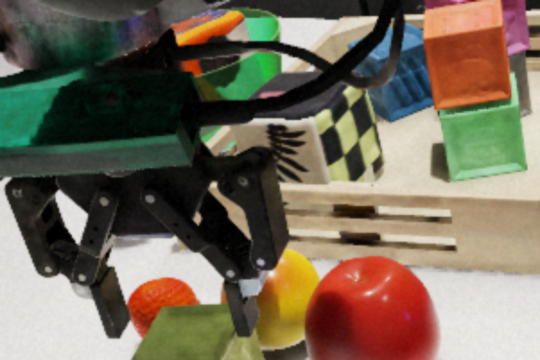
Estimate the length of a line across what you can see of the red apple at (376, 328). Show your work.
Actual span ≈ 7.4 cm
Edge pixels: (305, 328), (441, 328)
Span in pixels = 441 - 305 = 136 px
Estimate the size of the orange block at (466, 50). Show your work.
Actual span ≈ 7.4 cm
Edge pixels: (459, 3), (474, 103)
Span in pixels = √((474 - 459)² + (103 - 3)²) = 101 px
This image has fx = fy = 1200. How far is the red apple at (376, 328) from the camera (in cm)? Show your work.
Depth = focal length · actual span / span in pixels = 1200 · 7.4 / 136 = 65.3 cm
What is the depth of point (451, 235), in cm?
75.0
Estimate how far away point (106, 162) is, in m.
0.496
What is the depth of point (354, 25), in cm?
102.0
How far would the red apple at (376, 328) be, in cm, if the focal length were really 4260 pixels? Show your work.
Depth = focal length · actual span / span in pixels = 4260 · 7.4 / 136 = 231.8 cm
